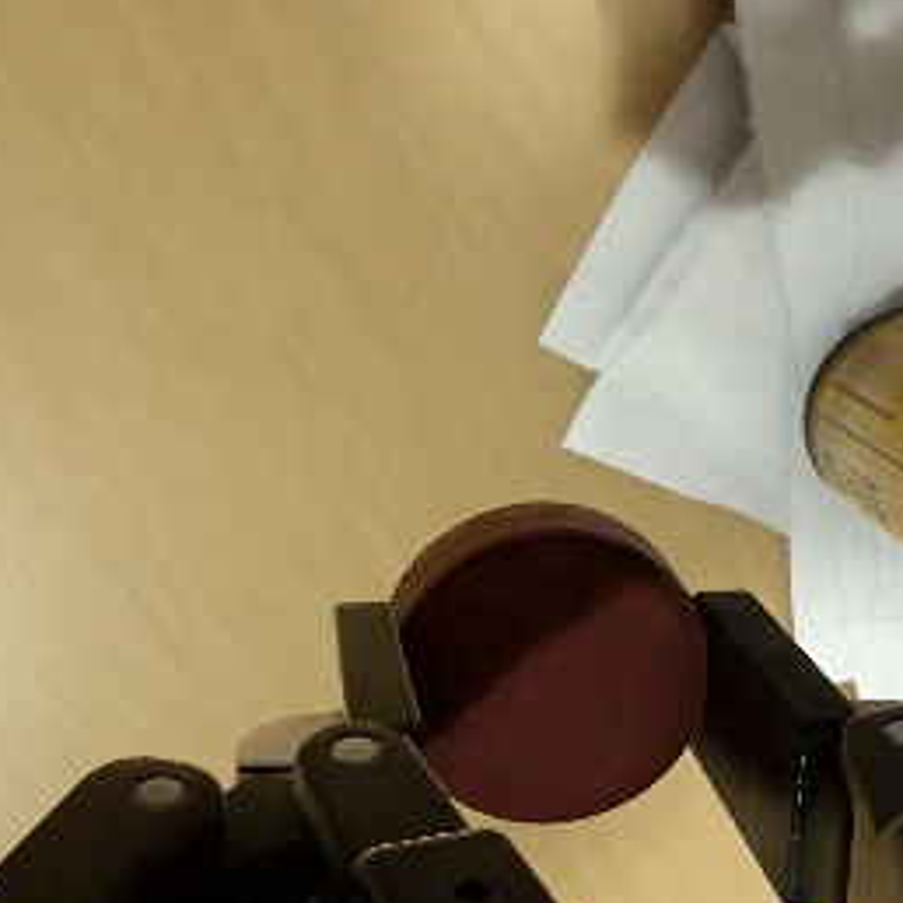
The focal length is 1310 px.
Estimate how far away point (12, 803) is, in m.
0.325
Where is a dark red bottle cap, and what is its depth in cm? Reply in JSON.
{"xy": [593, 617], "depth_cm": 15.9}
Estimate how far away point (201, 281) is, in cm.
28.5
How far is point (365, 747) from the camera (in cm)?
12.4
